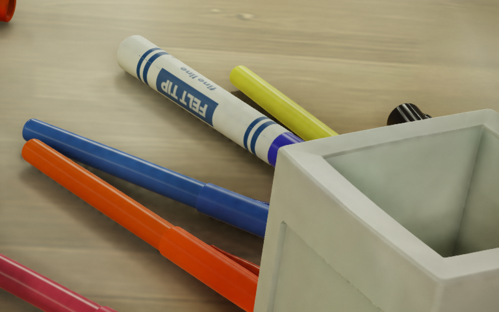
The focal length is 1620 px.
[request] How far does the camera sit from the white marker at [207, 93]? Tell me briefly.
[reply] Looks like 60.4 cm.
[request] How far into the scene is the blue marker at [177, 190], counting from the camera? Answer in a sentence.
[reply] It's about 54.9 cm away.
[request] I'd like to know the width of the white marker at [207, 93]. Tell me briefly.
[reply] Around 1.4 cm across.
